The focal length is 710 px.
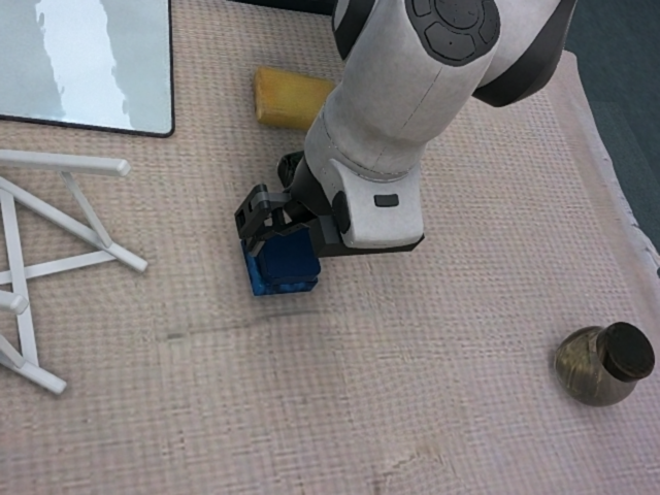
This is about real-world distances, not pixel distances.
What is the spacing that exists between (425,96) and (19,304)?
1.044 feet

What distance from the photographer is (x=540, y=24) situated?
534 mm

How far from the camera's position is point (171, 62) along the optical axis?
2.734ft

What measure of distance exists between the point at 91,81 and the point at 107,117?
0.049 metres

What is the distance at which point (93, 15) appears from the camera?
82.5 cm

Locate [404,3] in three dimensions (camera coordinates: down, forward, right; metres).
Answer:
(-0.153, 0.445, 0.047)

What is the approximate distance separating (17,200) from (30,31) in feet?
0.715

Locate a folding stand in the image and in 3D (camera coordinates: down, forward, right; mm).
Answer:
(8, 195), at (-50, 682, -309)

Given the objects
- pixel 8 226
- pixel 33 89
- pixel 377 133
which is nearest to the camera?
pixel 377 133

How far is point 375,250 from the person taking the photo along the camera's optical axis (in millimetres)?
583

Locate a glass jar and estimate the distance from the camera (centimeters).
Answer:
(586, 385), 77.1 centimeters

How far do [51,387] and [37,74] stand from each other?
0.348 m

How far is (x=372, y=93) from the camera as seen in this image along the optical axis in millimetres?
479

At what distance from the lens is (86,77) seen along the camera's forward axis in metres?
0.781

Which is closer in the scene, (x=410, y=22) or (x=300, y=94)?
(x=410, y=22)

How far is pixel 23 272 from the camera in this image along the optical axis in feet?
2.139

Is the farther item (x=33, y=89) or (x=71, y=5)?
(x=71, y=5)

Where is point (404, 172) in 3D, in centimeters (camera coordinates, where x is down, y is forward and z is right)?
(-5.8, 55.1, 5.8)

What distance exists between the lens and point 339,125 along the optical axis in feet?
1.722
